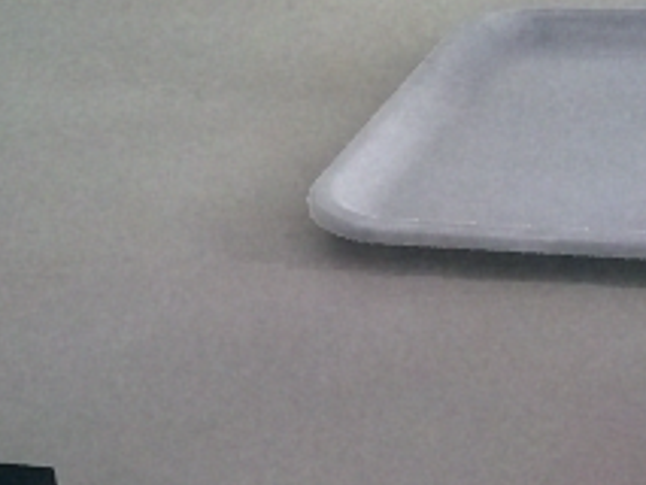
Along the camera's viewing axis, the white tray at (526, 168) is 573 mm out.
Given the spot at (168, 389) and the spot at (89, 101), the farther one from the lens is the spot at (89, 101).
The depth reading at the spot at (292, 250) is 544 mm.
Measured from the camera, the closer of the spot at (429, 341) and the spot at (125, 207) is the spot at (429, 341).
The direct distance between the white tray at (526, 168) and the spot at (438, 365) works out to 119 mm.
